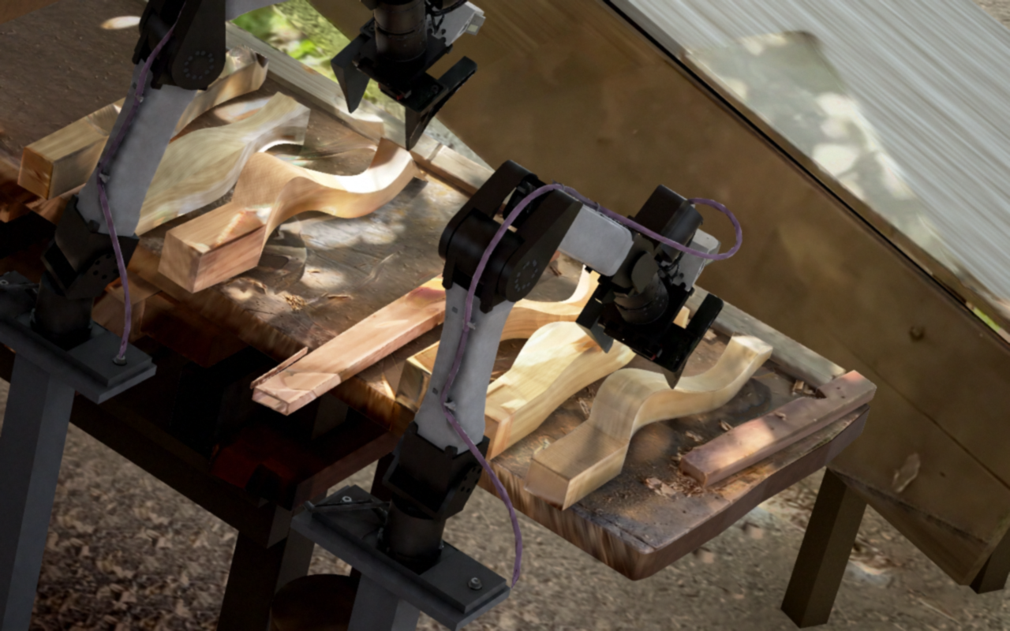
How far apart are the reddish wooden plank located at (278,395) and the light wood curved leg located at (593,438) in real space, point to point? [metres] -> Approximately 0.35 m.
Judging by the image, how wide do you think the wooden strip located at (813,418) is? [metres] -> Maybe 0.05 m.
